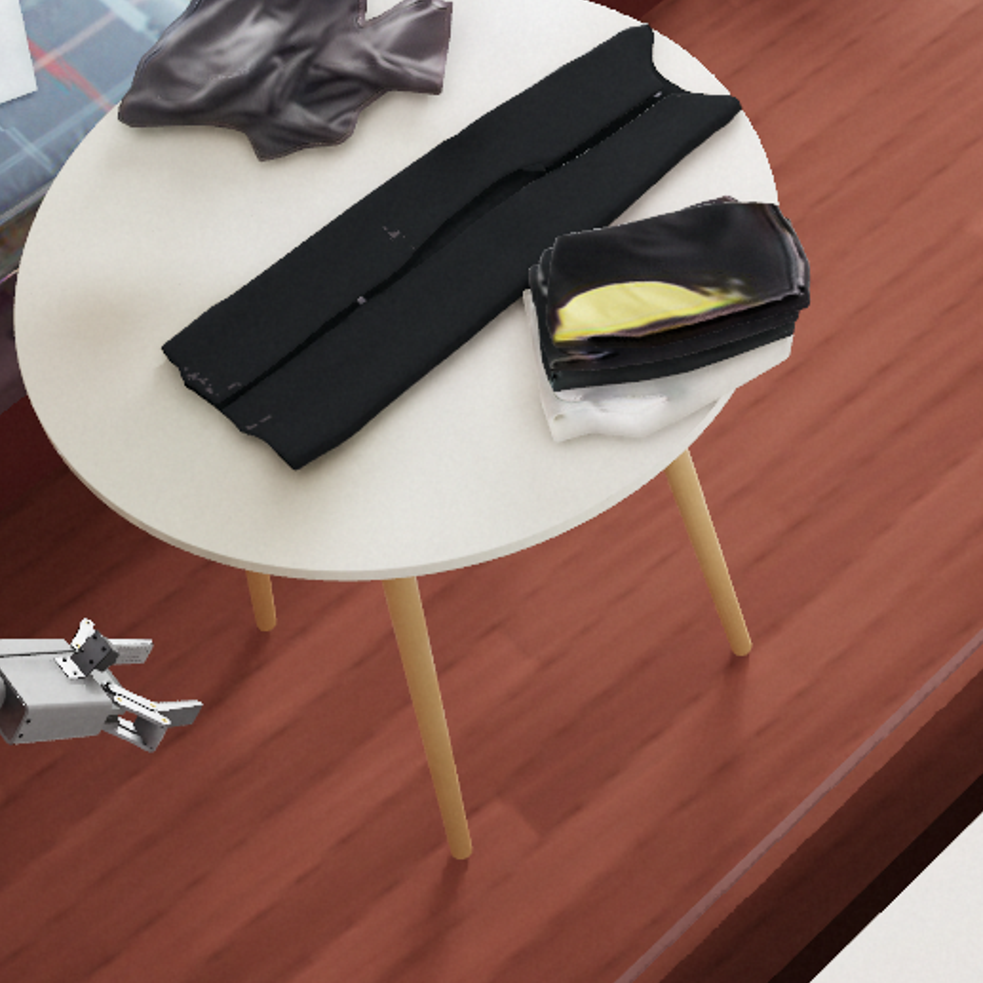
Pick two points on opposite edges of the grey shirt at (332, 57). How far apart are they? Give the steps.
Actual size: about 33.5 cm
Edges: (142, 57), (446, 57)
Apparent size = 446 - 142 = 304 px
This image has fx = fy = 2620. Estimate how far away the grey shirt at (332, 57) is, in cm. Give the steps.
Distance = focal length * actual size / apparent size = 2620 * 33.5 / 304 = 288.7 cm
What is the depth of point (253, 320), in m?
2.692
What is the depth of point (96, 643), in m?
2.322
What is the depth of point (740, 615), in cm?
323.9
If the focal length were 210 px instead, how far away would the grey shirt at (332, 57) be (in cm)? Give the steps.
Distance = focal length * actual size / apparent size = 210 * 33.5 / 304 = 23.1 cm
